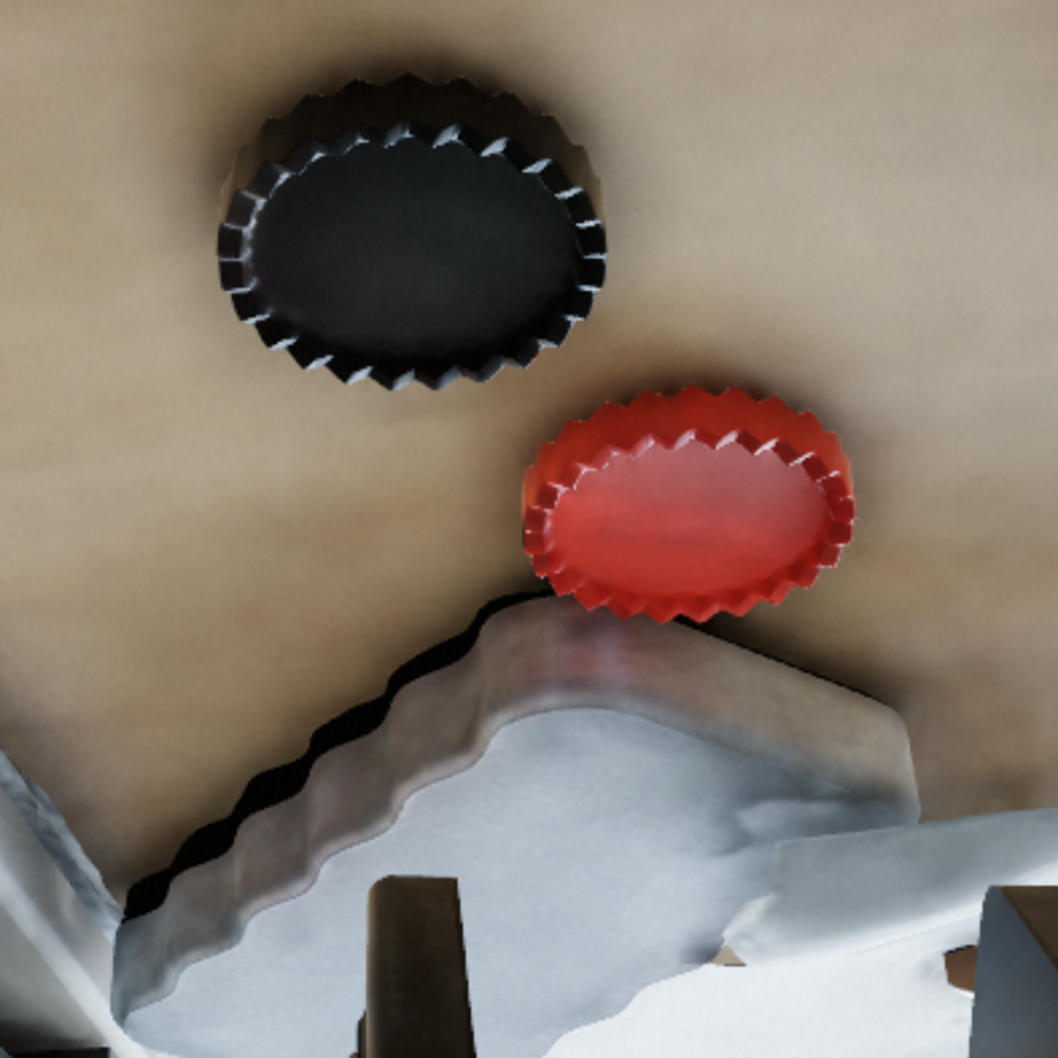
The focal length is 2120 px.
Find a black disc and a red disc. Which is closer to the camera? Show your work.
Black disc: pixel (407, 270), depth ≈ 17.7 cm
Red disc: pixel (593, 518), depth ≈ 20.8 cm
Compare the depths: 17.7 < 20.8
Answer: black disc
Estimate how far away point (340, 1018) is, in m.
0.28
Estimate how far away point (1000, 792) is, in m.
0.27
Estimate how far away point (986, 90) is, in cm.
16.6
